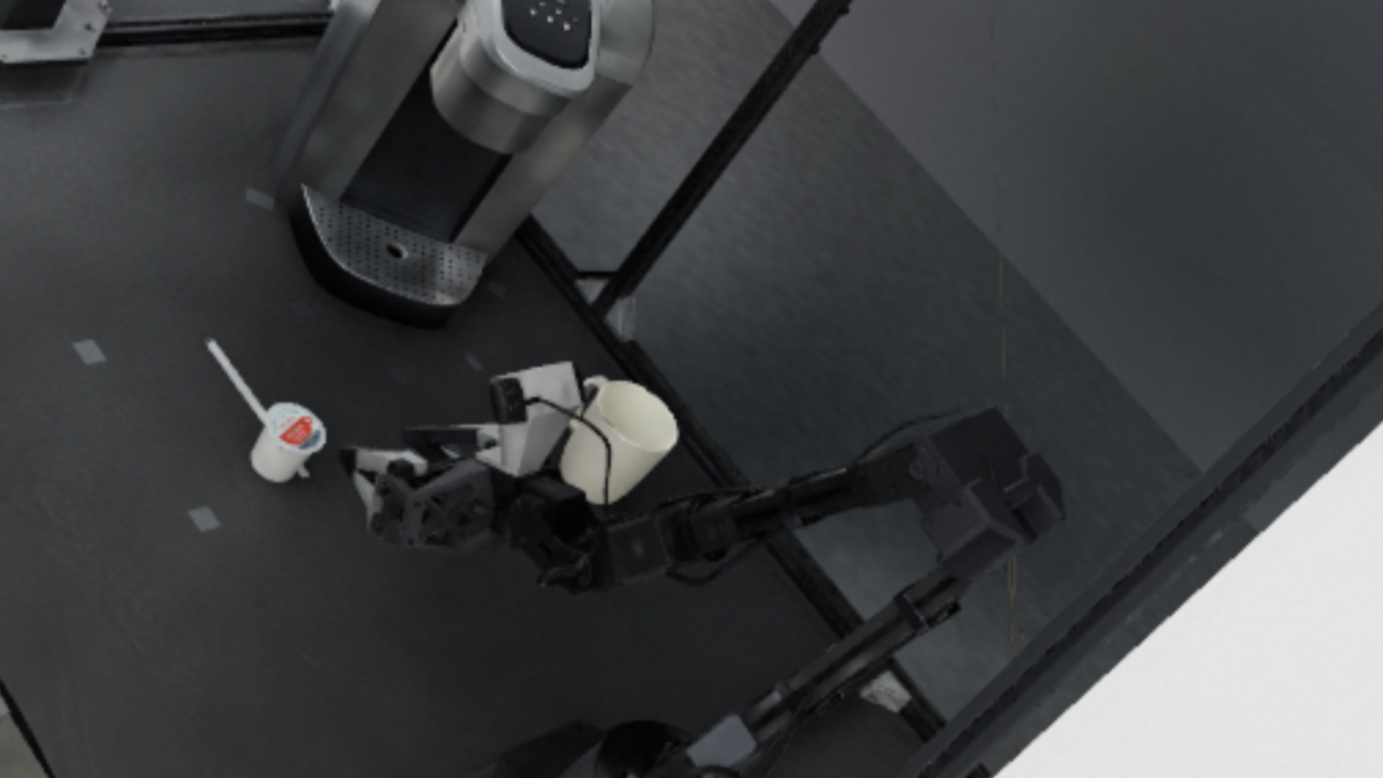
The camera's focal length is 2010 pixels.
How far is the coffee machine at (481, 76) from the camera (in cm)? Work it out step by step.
Actual size ≈ 25.6 cm
Edge pixels: (337, 7), (596, 131)
Size in pixels = √((596 - 337)² + (131 - 7)²) = 287 px
Distance = focal length · actual size / size in pixels = 2010 · 25.6 / 287 = 179.3 cm
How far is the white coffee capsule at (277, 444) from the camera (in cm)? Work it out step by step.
Actual size ≈ 5.9 cm
Edge pixels: (254, 468), (309, 413)
Size in pixels = √((309 - 254)² + (468 - 413)²) = 78 px
Distance = focal length · actual size / size in pixels = 2010 · 5.9 / 78 = 152.0 cm
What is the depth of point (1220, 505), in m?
0.763
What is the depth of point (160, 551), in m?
1.462
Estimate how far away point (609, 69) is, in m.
1.740
